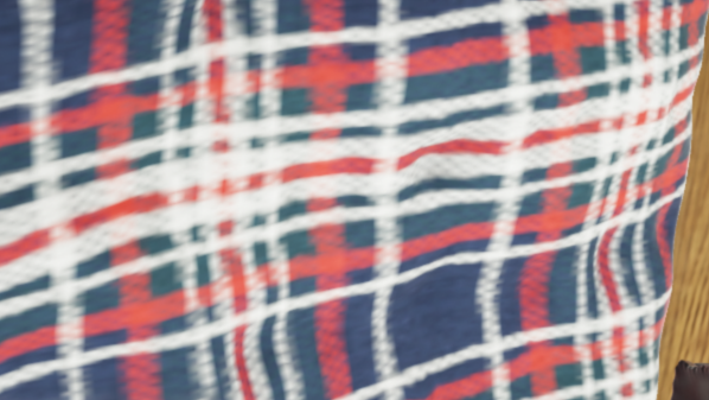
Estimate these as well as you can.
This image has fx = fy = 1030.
Depth-wise, of the surface at [163, 374] and the surface at [591, 248], the nearer is the surface at [163, 374].
Depth-wise, of the surface at [581, 33] and the surface at [98, 75], the nearer is the surface at [98, 75].
The camera is separated from the surface at [141, 140] by 6.9 in.
